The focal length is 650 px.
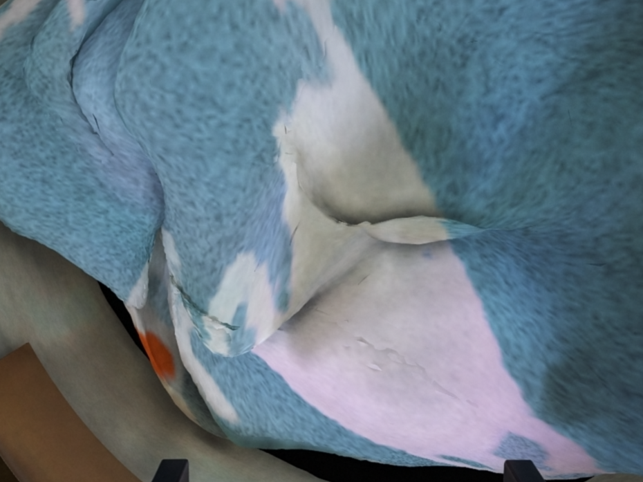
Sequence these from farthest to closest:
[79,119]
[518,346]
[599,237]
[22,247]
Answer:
[22,247]
[79,119]
[518,346]
[599,237]

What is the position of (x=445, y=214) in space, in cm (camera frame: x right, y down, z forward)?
(3.9, -0.9, 20.7)

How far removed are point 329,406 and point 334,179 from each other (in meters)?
0.08

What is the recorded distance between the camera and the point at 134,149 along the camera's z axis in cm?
26.2

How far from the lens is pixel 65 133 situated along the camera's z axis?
0.832ft

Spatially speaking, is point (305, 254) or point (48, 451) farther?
point (48, 451)

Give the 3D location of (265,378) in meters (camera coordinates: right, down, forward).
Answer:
(-0.023, 0.056, 0.269)

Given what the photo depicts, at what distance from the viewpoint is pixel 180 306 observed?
0.29 metres

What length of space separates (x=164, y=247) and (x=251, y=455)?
12.5 centimetres

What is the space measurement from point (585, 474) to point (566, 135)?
5.24 inches

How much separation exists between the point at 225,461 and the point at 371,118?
20.8 cm

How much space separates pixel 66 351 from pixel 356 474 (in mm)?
163

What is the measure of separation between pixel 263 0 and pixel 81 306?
0.631 ft

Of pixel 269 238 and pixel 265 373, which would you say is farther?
pixel 265 373

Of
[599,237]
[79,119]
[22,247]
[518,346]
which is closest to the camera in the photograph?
[599,237]

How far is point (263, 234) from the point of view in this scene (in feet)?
0.74

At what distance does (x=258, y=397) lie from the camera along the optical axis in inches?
11.20

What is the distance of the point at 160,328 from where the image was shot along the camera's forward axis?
31.4cm

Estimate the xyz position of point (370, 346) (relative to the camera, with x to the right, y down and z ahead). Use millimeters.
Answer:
(16, 34, 211)

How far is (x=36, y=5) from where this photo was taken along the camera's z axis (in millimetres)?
238

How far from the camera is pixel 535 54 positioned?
182 mm

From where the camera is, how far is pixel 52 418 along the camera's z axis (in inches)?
10.67

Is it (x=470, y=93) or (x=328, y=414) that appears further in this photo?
(x=328, y=414)
